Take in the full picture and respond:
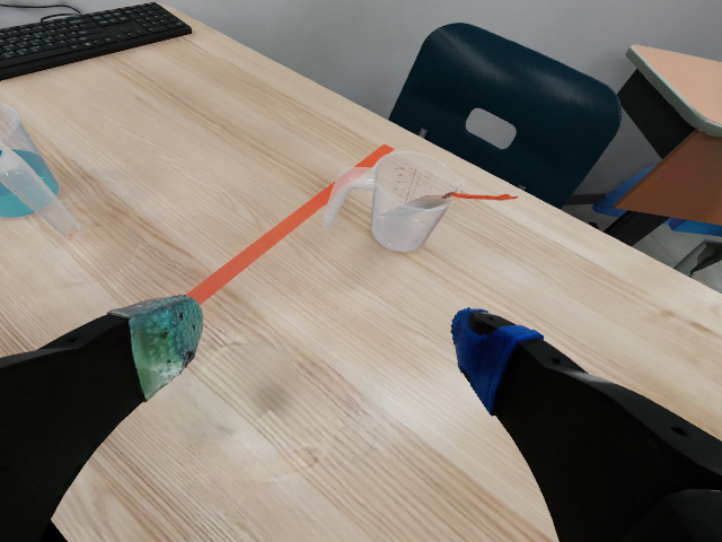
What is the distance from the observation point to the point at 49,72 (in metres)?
0.496

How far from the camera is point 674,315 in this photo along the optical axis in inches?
15.41

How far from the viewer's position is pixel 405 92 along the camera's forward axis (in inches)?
29.85

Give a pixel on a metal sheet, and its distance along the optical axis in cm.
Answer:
(433, 201), 30.1 cm

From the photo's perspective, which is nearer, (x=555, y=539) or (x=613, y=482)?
(x=613, y=482)

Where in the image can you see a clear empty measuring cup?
(402,228)

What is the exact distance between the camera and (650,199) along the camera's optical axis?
3.069ft

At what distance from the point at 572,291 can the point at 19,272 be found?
0.603m

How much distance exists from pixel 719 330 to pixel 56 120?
911 millimetres

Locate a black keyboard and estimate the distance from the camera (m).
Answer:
(54, 40), 0.520 m

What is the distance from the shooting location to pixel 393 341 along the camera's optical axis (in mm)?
321

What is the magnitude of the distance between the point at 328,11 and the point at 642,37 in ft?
3.367

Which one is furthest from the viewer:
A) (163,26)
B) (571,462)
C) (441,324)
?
(163,26)

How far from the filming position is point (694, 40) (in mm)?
1066

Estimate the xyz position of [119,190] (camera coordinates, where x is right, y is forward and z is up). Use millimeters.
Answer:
(-295, 383, 98)

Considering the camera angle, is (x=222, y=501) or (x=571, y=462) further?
(x=222, y=501)

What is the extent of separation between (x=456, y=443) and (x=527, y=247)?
0.273m

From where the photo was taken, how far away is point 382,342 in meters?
0.319

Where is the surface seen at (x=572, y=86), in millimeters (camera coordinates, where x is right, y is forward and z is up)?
(408, 607, 356)

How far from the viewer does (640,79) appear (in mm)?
977
